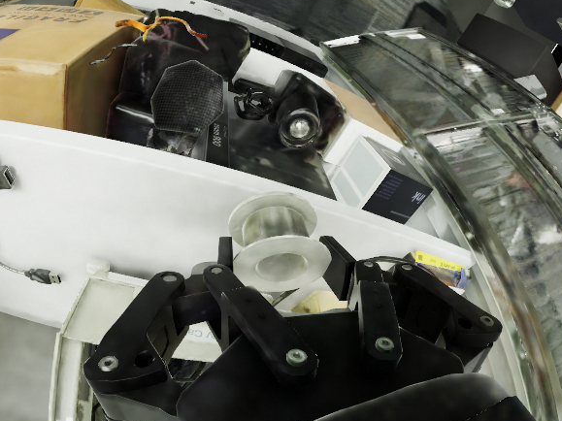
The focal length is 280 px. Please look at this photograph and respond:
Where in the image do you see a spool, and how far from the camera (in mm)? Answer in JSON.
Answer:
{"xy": [284, 258], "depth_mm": 165}

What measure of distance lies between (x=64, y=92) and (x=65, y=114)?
0.029 metres

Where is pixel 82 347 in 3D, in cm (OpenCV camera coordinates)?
(-13.6, 9.4, 14.5)

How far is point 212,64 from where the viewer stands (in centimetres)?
38.1

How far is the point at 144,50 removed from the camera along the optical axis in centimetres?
33.9

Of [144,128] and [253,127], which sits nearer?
[144,128]

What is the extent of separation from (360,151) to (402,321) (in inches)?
14.72

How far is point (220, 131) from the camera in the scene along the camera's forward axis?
358 millimetres

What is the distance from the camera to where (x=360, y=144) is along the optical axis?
1.482 ft

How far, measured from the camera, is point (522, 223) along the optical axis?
0.304m

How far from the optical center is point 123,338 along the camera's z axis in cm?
6.5

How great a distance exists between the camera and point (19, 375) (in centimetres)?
24.7

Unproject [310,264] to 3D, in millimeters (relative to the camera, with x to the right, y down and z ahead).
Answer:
(15, 28, 146)

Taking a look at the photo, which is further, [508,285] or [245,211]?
[508,285]

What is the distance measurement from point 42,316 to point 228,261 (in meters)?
0.416

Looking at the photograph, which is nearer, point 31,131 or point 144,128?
point 31,131

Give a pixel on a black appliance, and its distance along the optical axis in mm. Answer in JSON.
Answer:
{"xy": [314, 113], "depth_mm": 427}

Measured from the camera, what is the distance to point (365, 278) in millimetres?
110

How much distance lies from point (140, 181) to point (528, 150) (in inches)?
22.76
